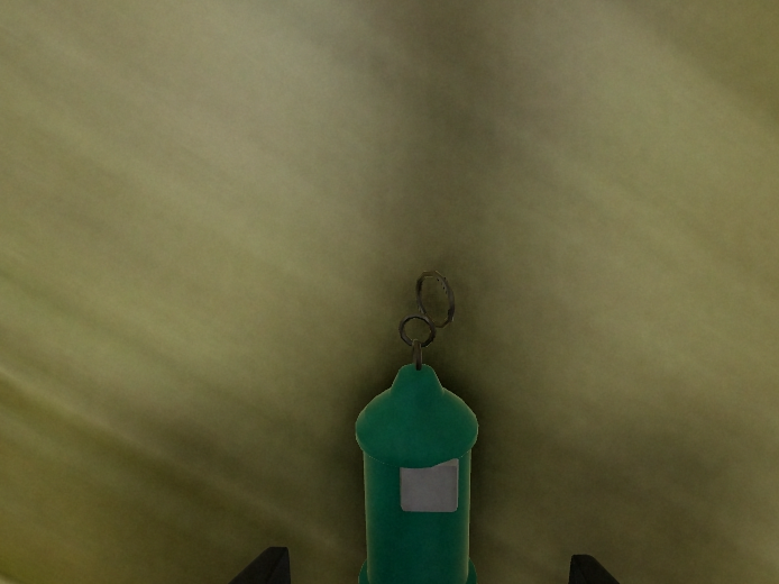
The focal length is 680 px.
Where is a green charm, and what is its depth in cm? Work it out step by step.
Position in the image: (400, 444)
Edge pixels: (356, 427), (477, 427)
Apparent size = 477 - 356 = 121 px
Actual size: about 1.7 cm
Depth = focal length * actual size / apparent size = 680 * 1.7 / 121 = 9.6 cm
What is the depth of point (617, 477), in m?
0.12
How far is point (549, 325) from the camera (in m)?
0.11
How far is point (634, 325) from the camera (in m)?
0.11
